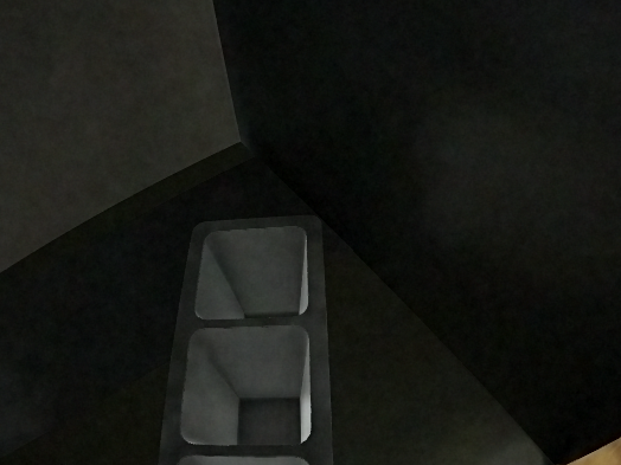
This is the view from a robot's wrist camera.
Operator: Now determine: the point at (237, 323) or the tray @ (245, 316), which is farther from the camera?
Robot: the tray @ (245, 316)
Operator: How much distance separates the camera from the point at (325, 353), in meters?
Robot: 0.129 meters
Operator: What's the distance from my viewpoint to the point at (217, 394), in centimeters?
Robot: 14.8 centimeters
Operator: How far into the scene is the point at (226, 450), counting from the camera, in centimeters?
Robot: 10.9 centimeters
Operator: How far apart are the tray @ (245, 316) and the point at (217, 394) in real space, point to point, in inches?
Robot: 2.2 inches
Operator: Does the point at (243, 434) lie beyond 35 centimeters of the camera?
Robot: no
